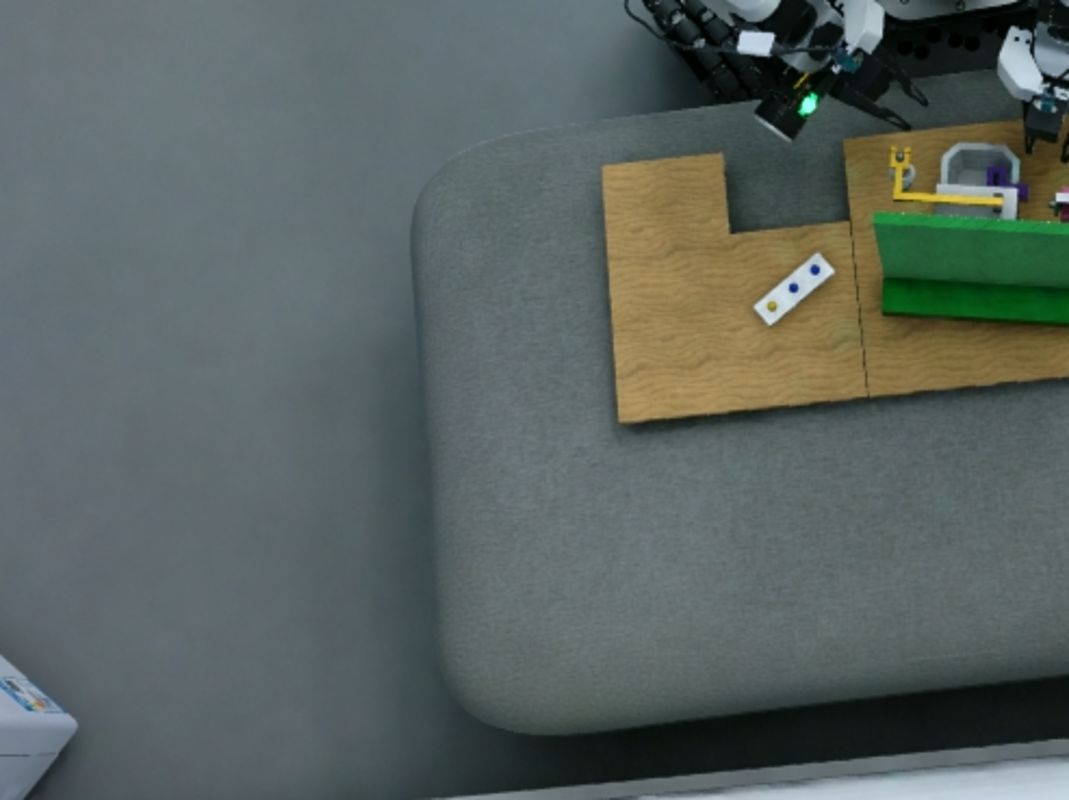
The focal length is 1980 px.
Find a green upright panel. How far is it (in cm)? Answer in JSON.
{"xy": [1015, 278], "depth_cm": 176.4}
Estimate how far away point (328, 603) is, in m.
2.16
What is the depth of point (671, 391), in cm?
181.3
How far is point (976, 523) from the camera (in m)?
1.79
